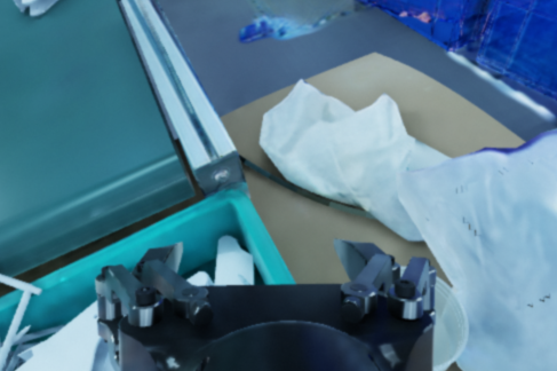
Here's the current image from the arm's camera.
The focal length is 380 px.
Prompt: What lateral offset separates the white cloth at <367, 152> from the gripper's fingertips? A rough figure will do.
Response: 12 cm to the right.

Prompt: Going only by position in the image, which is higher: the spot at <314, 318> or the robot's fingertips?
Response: The robot's fingertips.

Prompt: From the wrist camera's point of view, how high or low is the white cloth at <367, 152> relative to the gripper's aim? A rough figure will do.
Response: 4 cm up.

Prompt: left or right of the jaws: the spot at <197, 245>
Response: Left.

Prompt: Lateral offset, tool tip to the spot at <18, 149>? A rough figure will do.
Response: 22 cm to the left.

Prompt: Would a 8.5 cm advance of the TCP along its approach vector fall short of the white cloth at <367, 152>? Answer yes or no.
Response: Yes.

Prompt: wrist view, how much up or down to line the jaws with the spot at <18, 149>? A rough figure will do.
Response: 5 cm up.

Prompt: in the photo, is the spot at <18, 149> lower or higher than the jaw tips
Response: Higher.

